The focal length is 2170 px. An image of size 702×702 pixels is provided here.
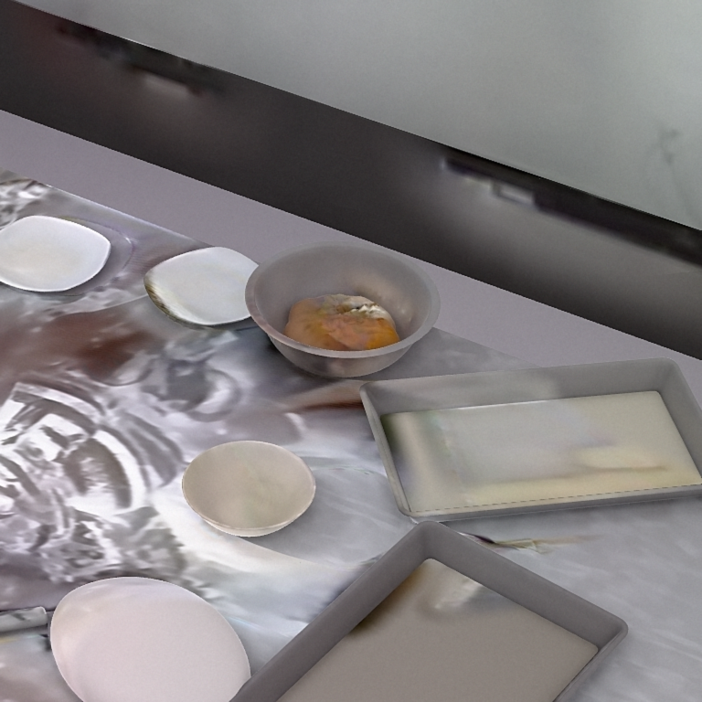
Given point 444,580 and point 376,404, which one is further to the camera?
point 376,404

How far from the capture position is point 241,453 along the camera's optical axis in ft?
9.664

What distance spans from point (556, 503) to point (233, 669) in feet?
1.769

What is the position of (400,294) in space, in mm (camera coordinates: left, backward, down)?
(-75, -3259, -85)

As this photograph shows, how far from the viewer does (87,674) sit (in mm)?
2596

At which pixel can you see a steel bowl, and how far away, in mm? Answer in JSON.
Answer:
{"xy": [389, 295], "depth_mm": 3272}

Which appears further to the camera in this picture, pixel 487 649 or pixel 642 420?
pixel 642 420

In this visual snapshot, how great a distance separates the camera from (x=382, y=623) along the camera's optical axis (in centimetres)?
275.4

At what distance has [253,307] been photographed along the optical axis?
3138 millimetres

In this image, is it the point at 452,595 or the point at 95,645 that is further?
the point at 452,595

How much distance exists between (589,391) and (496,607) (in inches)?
18.71

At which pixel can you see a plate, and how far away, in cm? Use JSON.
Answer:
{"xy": [184, 285], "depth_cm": 330.1}

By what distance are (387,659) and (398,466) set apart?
14.55 inches

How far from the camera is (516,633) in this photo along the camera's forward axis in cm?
275.4

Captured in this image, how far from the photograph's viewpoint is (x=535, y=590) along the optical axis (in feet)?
9.133

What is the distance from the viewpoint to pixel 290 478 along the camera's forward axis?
2928 mm

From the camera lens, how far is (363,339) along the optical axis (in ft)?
10.336

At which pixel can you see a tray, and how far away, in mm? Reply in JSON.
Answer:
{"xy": [564, 442], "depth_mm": 3059}

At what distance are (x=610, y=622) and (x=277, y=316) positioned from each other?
0.775 metres

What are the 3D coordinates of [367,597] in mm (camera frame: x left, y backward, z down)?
(-22, -2767, 315)
